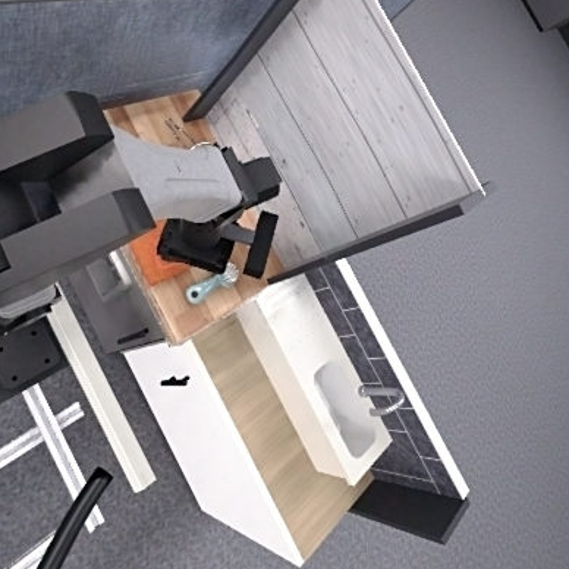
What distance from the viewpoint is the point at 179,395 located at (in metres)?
0.985

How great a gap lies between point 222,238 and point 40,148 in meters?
0.386

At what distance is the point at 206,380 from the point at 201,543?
65.7 cm

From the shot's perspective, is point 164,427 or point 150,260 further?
point 164,427

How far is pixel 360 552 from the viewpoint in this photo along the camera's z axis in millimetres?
1534

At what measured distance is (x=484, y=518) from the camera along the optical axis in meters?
1.867

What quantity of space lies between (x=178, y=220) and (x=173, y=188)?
1.006 ft

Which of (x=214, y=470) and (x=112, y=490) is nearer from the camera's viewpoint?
(x=214, y=470)

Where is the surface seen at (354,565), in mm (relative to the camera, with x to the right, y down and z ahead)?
(202, 831, 1514)

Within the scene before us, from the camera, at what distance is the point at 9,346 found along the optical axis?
22.16 inches

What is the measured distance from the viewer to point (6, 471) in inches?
41.42

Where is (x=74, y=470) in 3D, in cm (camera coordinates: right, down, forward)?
(-27.2, 22.9, 59.7)

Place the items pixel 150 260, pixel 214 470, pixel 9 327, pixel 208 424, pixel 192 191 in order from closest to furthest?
pixel 192 191, pixel 9 327, pixel 150 260, pixel 208 424, pixel 214 470

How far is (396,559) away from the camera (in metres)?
1.606

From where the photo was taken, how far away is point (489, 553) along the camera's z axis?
1842 mm

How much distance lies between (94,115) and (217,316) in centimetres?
52.6

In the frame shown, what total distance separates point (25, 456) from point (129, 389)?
0.873 feet

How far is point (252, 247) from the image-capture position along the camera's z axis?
0.584 metres

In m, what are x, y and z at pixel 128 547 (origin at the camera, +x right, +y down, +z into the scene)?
(-0.386, 0.620, 1.171)

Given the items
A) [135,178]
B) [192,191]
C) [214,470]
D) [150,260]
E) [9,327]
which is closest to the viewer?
[135,178]

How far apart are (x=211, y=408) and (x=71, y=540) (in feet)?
1.996

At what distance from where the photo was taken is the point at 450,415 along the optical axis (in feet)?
6.170
